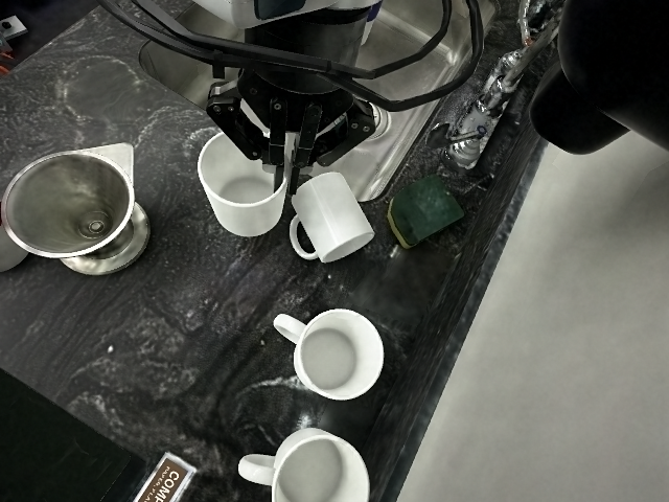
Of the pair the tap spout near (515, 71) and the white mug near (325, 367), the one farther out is the tap spout.
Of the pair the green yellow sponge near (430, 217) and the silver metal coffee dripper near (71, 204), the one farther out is the green yellow sponge.
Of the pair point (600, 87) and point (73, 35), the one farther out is point (73, 35).
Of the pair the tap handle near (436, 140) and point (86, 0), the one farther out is point (86, 0).
